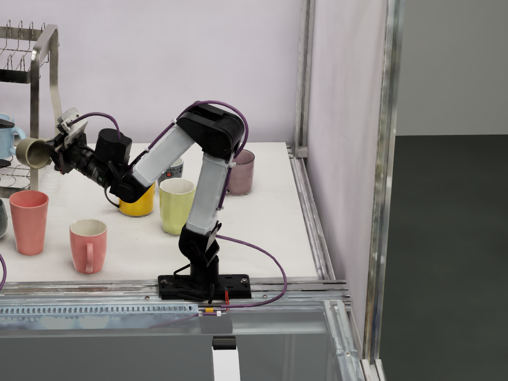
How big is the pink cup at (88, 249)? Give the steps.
Actual size ≈ 12.5 cm
Edges: (88, 218), (88, 274)
Size in the image = 274 − 218 = 56 px
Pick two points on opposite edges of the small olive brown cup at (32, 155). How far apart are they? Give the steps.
Actual size ≈ 7.5 cm
Edges: (27, 137), (37, 169)
Size in the image = √((37 − 27)² + (169 − 137)²) = 34 px
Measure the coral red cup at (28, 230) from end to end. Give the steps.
Actual size ≈ 14.7 cm
Edges: (28, 190), (28, 255)
Size in the image = 255 − 190 = 65 px
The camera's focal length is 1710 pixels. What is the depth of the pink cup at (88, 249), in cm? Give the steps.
Depth = focal length × actual size ÷ size in the image = 1710 × 12.5 ÷ 56 = 381.7 cm
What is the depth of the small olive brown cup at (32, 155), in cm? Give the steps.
Depth = focal length × actual size ÷ size in the image = 1710 × 7.5 ÷ 34 = 377.2 cm
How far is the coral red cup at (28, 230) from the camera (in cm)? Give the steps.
Depth = focal length × actual size ÷ size in the image = 1710 × 14.7 ÷ 65 = 386.7 cm
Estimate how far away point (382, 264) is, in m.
3.423
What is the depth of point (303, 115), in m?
4.426
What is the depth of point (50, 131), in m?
4.404
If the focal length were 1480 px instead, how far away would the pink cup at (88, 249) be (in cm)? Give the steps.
Depth = focal length × actual size ÷ size in the image = 1480 × 12.5 ÷ 56 = 330.4 cm
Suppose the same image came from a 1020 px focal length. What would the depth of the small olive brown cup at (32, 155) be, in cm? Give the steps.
Depth = focal length × actual size ÷ size in the image = 1020 × 7.5 ÷ 34 = 225.0 cm
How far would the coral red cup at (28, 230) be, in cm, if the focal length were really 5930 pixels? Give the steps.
Depth = focal length × actual size ÷ size in the image = 5930 × 14.7 ÷ 65 = 1341.1 cm
